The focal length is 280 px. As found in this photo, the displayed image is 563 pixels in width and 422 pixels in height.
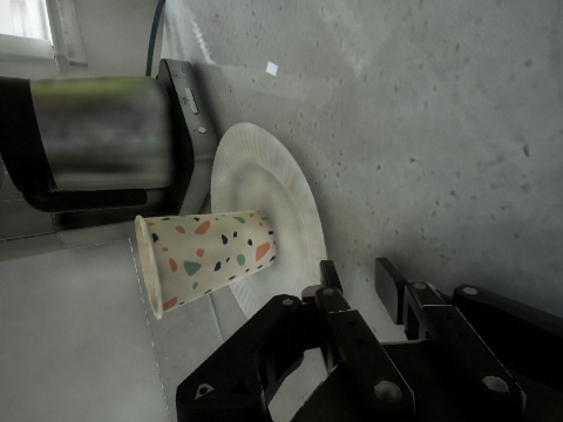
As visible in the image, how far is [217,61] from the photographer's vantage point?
0.327 m

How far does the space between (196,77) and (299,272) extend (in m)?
0.311

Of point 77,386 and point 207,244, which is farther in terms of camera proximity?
point 77,386

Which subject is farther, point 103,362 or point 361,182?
point 103,362

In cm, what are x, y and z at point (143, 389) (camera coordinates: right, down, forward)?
(-20.9, 27.3, 43.9)

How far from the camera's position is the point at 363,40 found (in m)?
0.157

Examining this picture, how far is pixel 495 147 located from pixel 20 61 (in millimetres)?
843

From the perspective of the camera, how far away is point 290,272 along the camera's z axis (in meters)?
0.261

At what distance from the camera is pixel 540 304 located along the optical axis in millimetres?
106

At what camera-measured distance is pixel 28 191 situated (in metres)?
0.300

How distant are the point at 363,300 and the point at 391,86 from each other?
0.136 m

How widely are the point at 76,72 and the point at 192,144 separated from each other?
0.521m

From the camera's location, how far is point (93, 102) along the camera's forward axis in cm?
32.5

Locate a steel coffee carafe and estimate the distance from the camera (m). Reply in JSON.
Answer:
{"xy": [134, 117], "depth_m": 0.339}

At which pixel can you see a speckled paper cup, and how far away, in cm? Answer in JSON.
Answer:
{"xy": [183, 270], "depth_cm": 22.0}

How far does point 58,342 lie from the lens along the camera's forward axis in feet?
1.399

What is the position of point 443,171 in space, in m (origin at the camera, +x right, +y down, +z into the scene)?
(0.078, -0.019, 0.130)

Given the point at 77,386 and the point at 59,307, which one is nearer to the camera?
the point at 77,386

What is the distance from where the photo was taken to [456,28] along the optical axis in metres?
0.116
